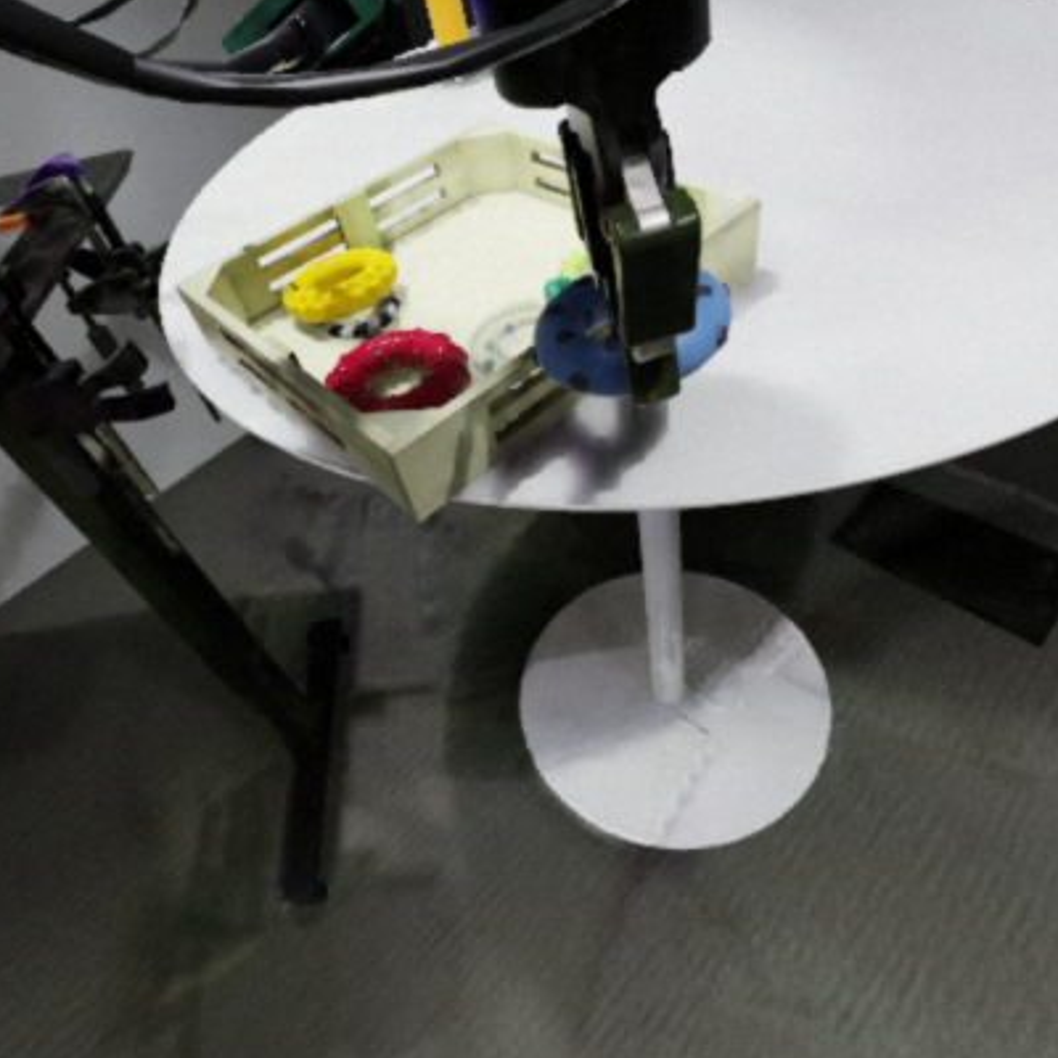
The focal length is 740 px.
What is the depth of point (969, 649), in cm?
142.6
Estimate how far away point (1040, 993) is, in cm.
107.2
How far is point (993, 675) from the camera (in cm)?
138.5
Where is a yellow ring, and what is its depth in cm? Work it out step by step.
Position in the image: (374, 279)
Edges: (285, 307), (396, 263)
Size in pixels = √((396 - 285)² + (307 - 263)²) = 119 px
Real size ≈ 8.7 cm
Distance = focal length × real size / size in pixels = 740 × 8.7 / 119 = 54.1 cm
